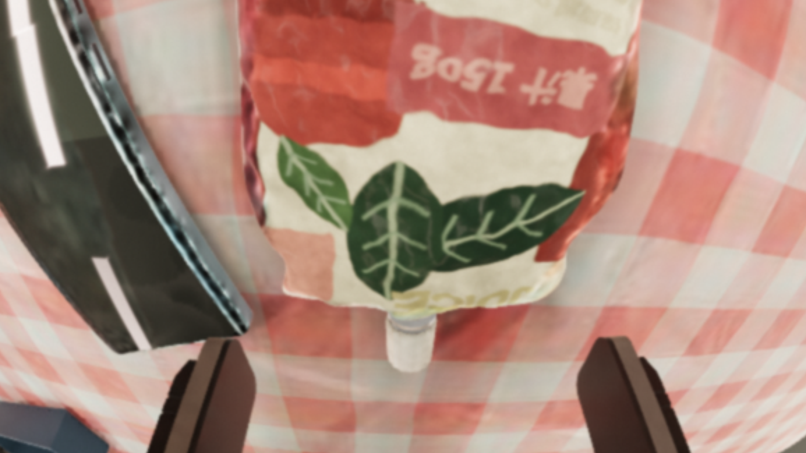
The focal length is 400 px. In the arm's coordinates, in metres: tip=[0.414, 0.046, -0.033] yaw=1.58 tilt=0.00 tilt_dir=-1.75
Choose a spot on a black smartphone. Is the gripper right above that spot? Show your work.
Black smartphone: pixel (14, 98)
Where the gripper would land: (418, 315)
Gap right in the image ≈ -0.111 m
Gap up in the image ≈ 0.071 m
Image right, in the arm's axes = (cos(yaw), sin(yaw)) = (cos(1.58), sin(1.58)) = (-0.009, 1.000)
Image up, in the arm's axes = (-sin(yaw), cos(yaw)) = (-1.000, -0.009)
Move = gap right × image right + gap up × image up = -0.111 × (-0.009, 1.000) + 0.071 × (-1.000, -0.009) = (-0.070, -0.112) m
Goal = tip + move = (0.414, 0.046) + (-0.070, -0.112) = (0.344, -0.066) m
Length of the move = √((-0.070)² + (-0.112)²) = 0.132 m
Lined up (within 0.02 m)? 0.132 ≥ 0.02, so no
